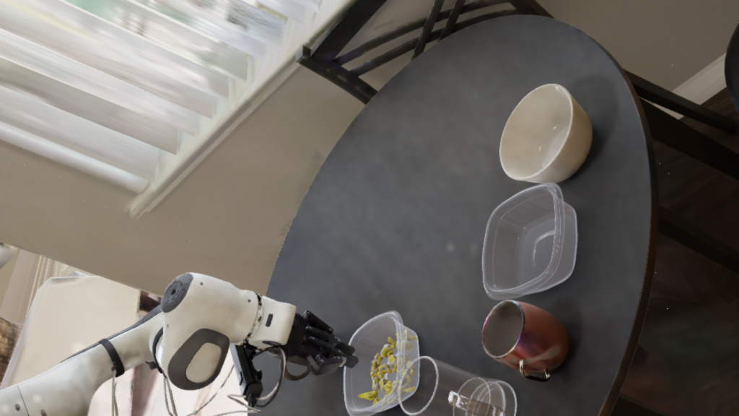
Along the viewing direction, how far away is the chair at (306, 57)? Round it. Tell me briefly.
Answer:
About 2.4 meters.
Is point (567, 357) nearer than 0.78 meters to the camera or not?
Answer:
no
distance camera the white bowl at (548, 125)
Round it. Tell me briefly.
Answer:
About 1.9 meters.
